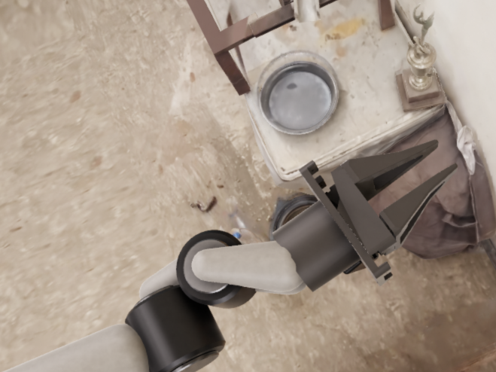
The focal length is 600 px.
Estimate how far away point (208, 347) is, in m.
0.450
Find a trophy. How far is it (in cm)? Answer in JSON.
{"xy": [429, 92], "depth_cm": 115.0}
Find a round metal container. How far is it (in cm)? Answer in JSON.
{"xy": [298, 86], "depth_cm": 124.6}
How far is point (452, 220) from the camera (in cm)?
127.8
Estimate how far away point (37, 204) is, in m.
1.863
